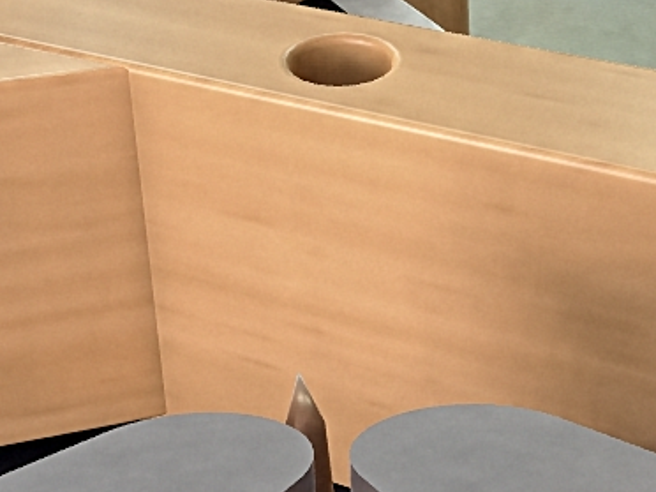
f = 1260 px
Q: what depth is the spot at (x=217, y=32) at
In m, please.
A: approx. 0.161 m
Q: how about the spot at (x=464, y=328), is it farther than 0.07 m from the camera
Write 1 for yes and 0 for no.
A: 1
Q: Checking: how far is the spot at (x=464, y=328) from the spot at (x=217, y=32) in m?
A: approx. 0.049 m
